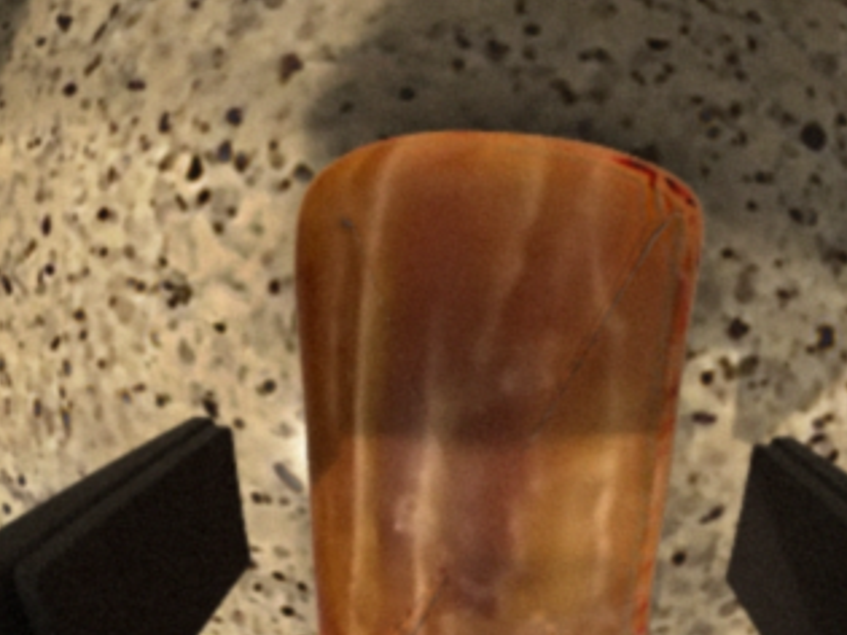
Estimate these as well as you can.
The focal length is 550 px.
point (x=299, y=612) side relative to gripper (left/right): Left
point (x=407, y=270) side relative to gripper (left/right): Left
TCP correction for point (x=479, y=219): 0cm to the left; 4cm up
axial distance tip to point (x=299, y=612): 3cm
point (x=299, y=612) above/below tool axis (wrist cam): 4cm down
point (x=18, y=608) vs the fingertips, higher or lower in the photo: Lower
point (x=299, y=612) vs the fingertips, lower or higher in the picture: Lower
